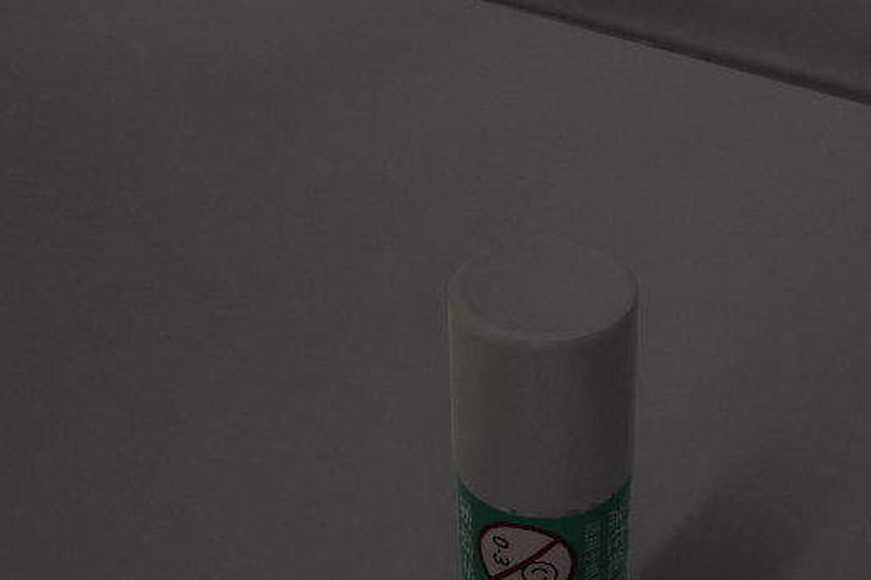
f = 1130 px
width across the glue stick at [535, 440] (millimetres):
19
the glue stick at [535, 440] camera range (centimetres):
10.9
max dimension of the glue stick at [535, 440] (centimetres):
2.8
